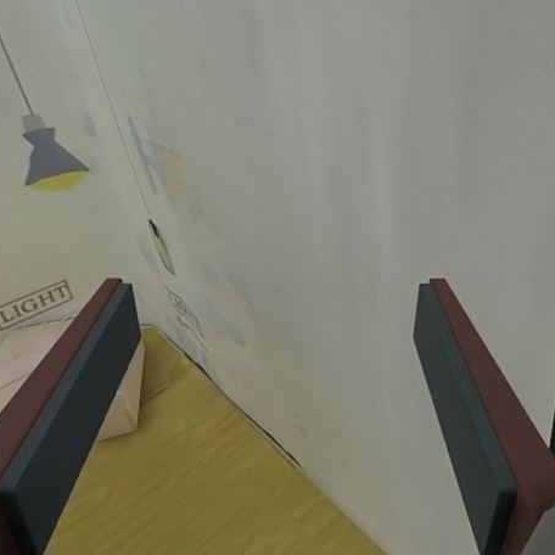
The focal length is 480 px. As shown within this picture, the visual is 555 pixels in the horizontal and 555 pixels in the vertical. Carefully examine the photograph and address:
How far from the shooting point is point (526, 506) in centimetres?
7.9

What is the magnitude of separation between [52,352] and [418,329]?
0.298 feet

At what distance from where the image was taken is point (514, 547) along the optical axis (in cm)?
8.5

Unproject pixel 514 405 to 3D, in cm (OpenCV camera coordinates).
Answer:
(4.6, 2.4, 9.4)

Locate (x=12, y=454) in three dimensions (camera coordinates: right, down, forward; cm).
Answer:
(-4.5, 2.9, 9.1)

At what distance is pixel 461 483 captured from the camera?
10.1 cm

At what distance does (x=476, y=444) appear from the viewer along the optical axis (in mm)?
92

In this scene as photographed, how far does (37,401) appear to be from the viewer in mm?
100

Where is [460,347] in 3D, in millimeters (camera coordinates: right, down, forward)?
(41, 15, 108)

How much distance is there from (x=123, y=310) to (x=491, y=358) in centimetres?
9.0

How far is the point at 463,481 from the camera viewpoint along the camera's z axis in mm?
101

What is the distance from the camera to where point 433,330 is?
0.386 ft

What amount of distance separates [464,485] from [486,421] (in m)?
0.016

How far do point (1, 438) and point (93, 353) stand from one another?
0.024 m

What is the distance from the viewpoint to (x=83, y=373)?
109 mm

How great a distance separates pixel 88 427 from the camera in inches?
4.45
